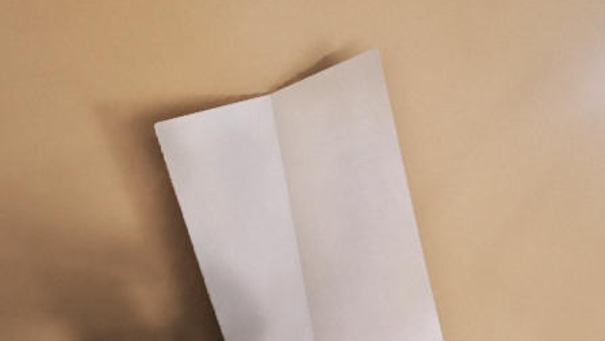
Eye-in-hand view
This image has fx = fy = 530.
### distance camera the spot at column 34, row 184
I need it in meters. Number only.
0.13

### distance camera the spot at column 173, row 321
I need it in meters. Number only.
0.14

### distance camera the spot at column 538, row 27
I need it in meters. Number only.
0.23

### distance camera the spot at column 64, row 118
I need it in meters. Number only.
0.14

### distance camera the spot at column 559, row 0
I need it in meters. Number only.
0.25

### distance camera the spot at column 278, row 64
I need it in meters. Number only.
0.17

